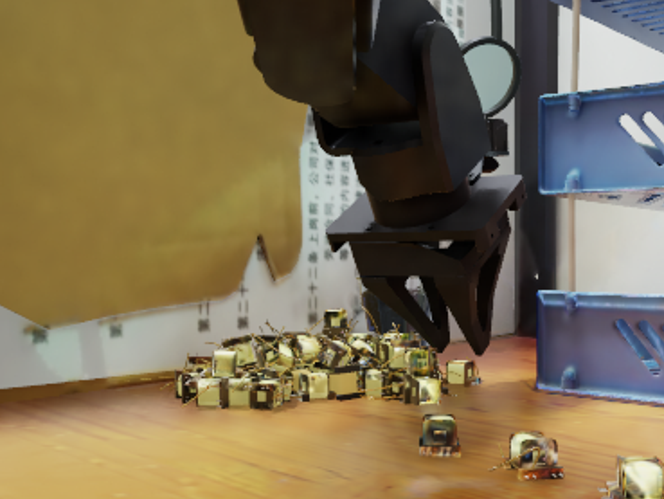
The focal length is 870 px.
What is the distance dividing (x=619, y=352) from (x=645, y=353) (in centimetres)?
15.2

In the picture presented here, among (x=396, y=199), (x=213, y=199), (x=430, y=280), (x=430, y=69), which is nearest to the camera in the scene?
(x=430, y=69)

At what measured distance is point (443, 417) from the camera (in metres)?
0.364

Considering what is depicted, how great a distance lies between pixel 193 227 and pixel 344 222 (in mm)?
116

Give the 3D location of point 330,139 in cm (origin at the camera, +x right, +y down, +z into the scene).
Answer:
(-0.1, -6.0, 48.0)

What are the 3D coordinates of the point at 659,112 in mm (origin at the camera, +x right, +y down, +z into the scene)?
(176, -73, 469)

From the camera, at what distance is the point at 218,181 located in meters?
0.587

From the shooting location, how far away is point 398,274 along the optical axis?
1.607 feet

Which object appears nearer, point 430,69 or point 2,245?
point 430,69

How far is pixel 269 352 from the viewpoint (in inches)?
19.57

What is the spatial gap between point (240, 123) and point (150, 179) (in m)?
0.082

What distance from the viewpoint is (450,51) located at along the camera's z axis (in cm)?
44.8

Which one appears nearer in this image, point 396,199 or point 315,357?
point 396,199

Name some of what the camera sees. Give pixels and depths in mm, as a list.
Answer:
- yellow coil (632,487): 282 mm
- round magnifying glass (495,76): 604 mm

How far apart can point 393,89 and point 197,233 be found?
205 millimetres

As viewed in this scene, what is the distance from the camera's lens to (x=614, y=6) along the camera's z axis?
20.67 inches

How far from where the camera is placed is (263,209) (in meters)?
0.613

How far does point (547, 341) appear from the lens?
1.676 feet
